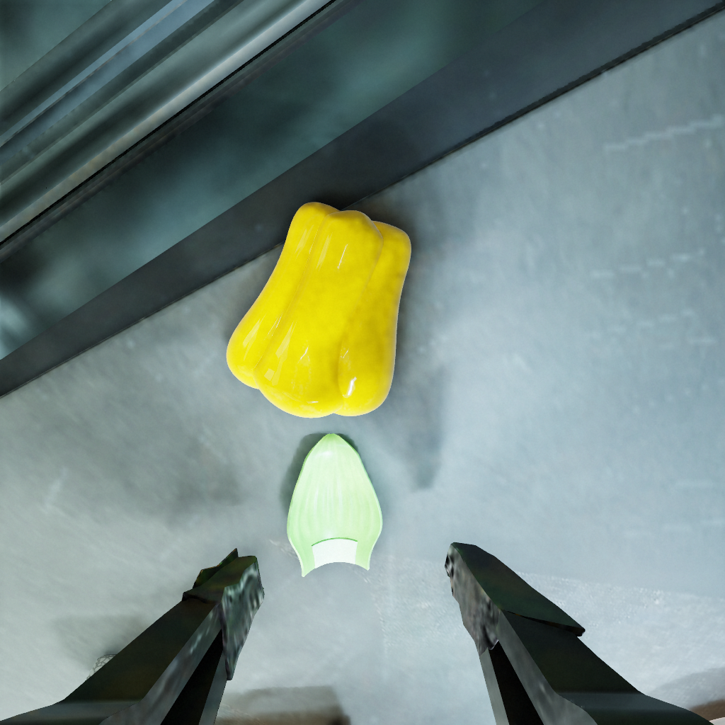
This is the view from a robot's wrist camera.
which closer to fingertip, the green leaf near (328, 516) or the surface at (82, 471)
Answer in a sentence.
Closer one's the green leaf near (328, 516).
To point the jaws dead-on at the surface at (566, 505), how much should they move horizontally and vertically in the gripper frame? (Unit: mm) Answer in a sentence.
79 millimeters right and 6 millimeters up should do it.
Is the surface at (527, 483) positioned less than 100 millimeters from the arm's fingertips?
yes
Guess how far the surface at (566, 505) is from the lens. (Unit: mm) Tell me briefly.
155 millimeters, roughly.
